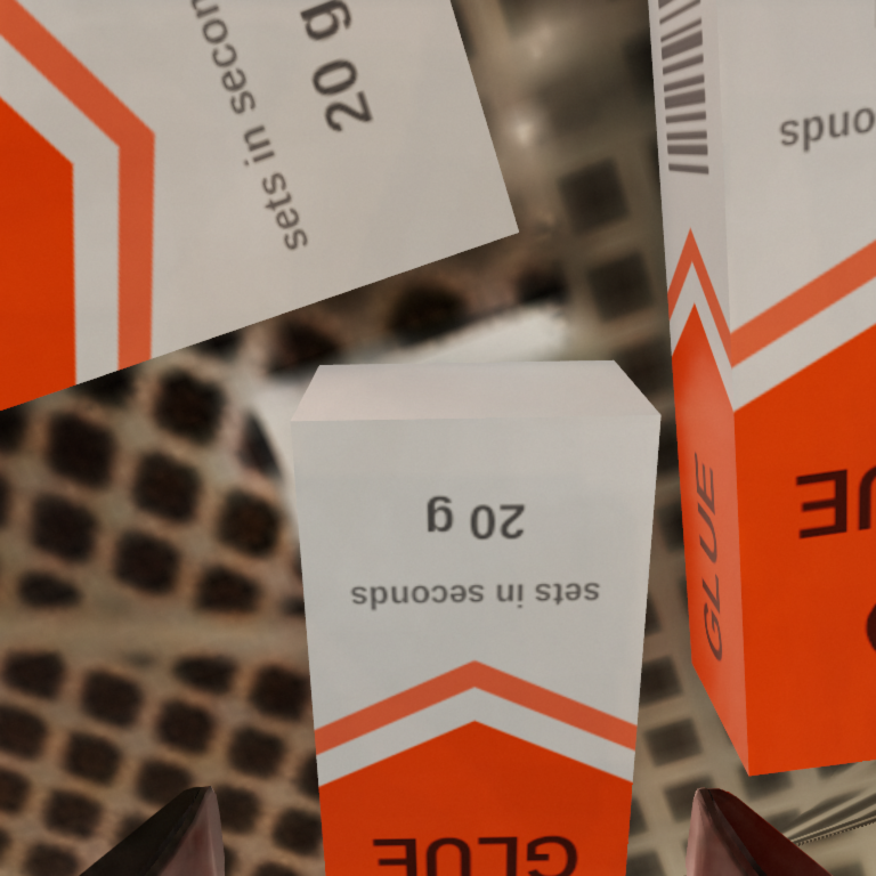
Q1. Sideways and up-down adjustment to point the claw at the loose glue box at pixel (445,744)? Use a full sentence.
A1. The planar move that aligns the end effector with the loose glue box at pixel (445,744) is 0.0 inches left and 0.3 inches up.

Q2. Would you say the surface at (634,662) is less than 2 inches from the gripper's fingertips?
A2. Yep.

Q3. How far left or right should I steer the arm to line up with the surface at (772,168)? Use a full sentence.
A3. The horizontal offset in the image from the tool tip to the surface at (772,168) is 1.2 inches right.

Q4. To line the hand up with the surface at (220,397), how far left or right, and how far up or down? Use a full sentence.
A4. Getting the TCP in line with the surface at (220,397) takes 1.2 inches left and 1.7 inches up.

